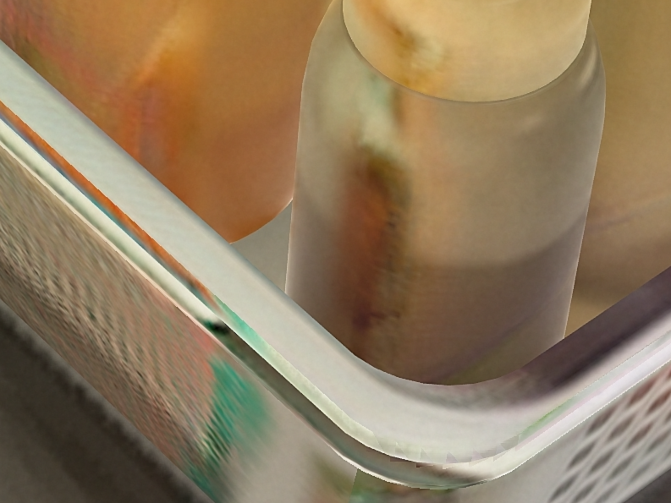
Depth order question: does the spot at pixel 621,281 come after the spot at pixel 556,17 going away from the camera? Answer yes or no.
Yes.

From where this photo was taken, how far away is the spot at pixel 178,36?
63.0 centimetres.

distance camera the spot at pixel 372,329
58.7 centimetres.

camera to the spot at pixel 310,235 distance pls
58.5 centimetres.

